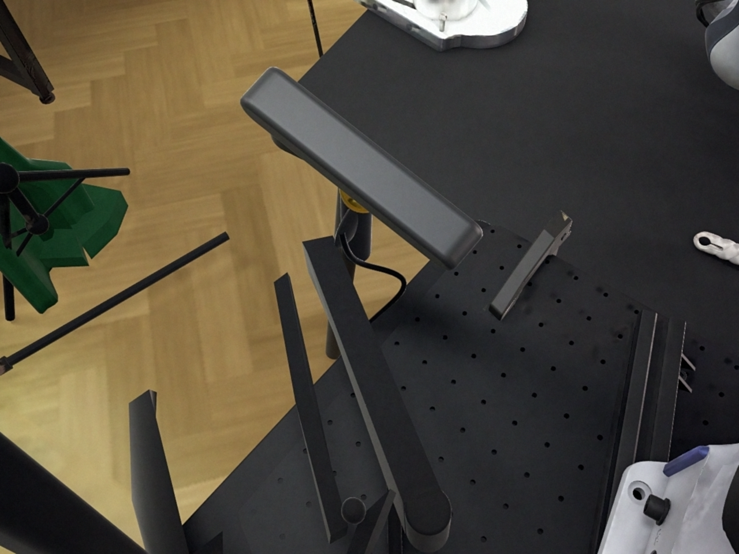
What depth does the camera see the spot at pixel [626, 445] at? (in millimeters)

492 mm

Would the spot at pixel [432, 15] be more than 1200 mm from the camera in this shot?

no

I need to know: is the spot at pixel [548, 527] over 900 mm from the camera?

no

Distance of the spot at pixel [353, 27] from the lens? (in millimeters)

947 mm

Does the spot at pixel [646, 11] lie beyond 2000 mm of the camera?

no

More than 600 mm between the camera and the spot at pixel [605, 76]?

yes

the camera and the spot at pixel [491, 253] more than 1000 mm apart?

no

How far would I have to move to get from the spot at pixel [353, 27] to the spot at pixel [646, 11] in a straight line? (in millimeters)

426 mm

